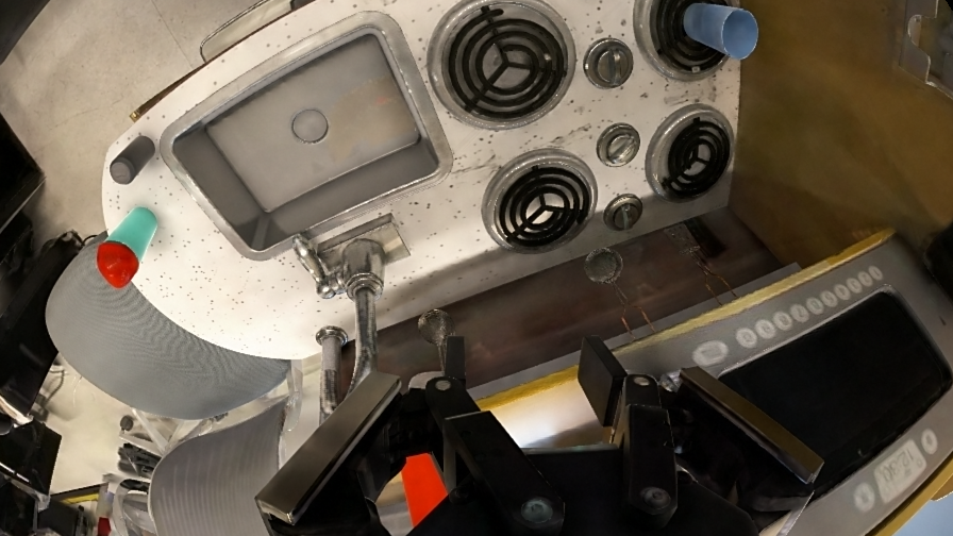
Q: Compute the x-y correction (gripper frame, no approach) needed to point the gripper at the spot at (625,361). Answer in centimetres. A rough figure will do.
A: Move 7 centimetres right and 3 centimetres down.
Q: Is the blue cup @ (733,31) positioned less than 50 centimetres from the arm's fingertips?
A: yes
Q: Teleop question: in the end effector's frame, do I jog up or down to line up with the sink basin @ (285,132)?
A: It's up in the gripper's frame.
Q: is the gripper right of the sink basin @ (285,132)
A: yes
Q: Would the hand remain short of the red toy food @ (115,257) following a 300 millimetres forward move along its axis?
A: no
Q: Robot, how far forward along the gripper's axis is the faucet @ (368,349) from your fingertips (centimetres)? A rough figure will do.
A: 14 centimetres from the fingertips.
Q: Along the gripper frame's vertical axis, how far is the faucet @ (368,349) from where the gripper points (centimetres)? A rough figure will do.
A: It's 7 centimetres down in the gripper's frame.
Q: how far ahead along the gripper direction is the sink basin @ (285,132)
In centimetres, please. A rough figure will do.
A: 27 centimetres ahead.
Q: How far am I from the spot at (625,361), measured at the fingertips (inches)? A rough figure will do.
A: Approximately 4 inches.
